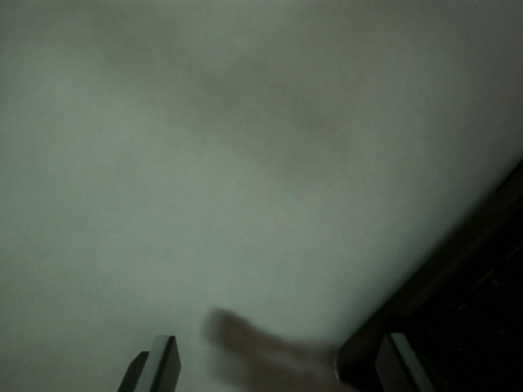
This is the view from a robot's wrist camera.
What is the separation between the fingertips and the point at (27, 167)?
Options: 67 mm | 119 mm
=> 119 mm
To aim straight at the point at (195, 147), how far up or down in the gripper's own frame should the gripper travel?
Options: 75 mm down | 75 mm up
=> 75 mm up
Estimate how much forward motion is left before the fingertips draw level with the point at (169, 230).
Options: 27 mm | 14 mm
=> 14 mm
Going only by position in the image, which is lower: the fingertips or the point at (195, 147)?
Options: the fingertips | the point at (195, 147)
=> the fingertips
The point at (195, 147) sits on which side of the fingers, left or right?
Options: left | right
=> left
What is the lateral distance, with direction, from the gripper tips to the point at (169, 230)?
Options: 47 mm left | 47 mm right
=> 47 mm left
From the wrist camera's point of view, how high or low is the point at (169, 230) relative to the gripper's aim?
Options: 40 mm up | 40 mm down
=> 40 mm up
